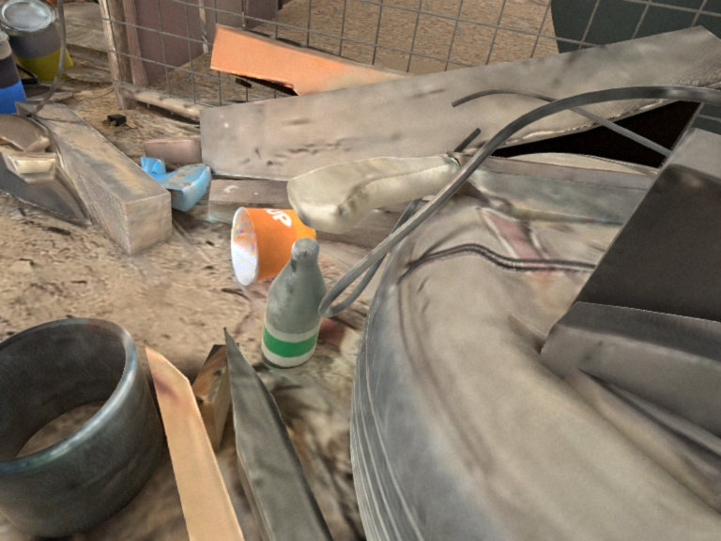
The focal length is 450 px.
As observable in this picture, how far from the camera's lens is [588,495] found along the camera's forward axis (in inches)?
7.81

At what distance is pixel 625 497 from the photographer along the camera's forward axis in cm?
19.7

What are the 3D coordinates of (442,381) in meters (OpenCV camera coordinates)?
(0.045, 0.060, 0.246)

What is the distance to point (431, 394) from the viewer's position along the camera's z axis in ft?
0.811

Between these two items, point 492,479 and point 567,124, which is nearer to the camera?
point 492,479

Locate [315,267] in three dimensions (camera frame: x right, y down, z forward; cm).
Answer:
(-4.0, -0.3, 40.5)

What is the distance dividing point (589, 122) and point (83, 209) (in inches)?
24.82

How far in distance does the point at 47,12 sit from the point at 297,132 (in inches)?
23.64

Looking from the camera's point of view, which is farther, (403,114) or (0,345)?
(403,114)

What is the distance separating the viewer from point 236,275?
22.31 inches

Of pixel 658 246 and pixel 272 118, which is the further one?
pixel 272 118

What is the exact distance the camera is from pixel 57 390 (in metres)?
0.390

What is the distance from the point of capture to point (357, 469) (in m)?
0.341

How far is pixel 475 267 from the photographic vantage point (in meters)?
0.305

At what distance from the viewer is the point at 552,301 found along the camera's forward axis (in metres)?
0.296

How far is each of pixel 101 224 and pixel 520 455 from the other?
0.572m

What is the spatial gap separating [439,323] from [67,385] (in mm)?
334

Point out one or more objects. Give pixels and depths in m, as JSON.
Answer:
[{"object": "dark metal pot", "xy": [31, 383], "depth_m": 0.371}, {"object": "grey slat", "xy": [257, 446], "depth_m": 0.326}, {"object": "long wooden beam", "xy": [129, 216], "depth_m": 0.534}, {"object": "small wooden block", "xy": [36, 166], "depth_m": 0.597}, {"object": "light orange wooden slat", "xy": [211, 515], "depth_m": 0.281}]
